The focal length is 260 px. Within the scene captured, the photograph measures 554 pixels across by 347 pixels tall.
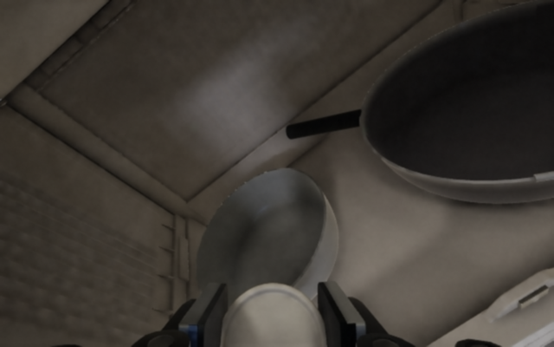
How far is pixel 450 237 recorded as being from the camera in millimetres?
203

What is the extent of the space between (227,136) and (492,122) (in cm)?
27.4

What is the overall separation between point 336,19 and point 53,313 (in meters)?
0.357

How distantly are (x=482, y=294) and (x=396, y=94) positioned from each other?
0.701 ft

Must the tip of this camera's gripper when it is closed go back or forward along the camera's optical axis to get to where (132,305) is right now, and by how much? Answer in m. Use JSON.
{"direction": "forward", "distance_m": 0.116}

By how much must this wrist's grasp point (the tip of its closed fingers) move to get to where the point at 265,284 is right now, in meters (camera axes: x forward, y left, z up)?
(-0.005, 0.003, 0.010)

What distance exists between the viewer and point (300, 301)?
0.303 feet

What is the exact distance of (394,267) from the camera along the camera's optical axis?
0.212 meters

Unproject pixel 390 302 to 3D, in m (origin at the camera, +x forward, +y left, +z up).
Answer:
(0.198, -0.086, -0.097)

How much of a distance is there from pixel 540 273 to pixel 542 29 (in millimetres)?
239

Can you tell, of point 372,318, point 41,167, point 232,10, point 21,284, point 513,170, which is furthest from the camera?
point 232,10

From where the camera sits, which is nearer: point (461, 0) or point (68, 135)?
point (68, 135)

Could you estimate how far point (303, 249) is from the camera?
268mm

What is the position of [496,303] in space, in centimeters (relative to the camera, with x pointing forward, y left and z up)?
(13.3, -11.2, -6.6)

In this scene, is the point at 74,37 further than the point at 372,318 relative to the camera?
Yes

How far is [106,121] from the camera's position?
278mm

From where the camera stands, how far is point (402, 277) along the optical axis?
0.669 ft

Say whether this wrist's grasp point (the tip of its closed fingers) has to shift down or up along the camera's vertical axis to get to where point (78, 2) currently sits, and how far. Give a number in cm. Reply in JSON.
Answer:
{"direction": "up", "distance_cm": 15.8}

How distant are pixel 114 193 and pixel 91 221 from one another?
52 mm

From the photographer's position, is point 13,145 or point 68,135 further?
point 68,135

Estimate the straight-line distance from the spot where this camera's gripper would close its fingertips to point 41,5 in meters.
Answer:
0.174

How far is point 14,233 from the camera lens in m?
0.177

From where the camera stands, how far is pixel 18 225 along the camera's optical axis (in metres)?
0.183

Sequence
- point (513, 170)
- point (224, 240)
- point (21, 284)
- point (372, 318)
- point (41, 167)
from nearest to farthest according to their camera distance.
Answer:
1. point (372, 318)
2. point (21, 284)
3. point (513, 170)
4. point (41, 167)
5. point (224, 240)

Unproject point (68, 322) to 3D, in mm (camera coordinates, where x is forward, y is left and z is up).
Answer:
(171, 136, -97)

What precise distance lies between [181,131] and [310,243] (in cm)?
19.4

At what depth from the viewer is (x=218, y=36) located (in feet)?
0.876
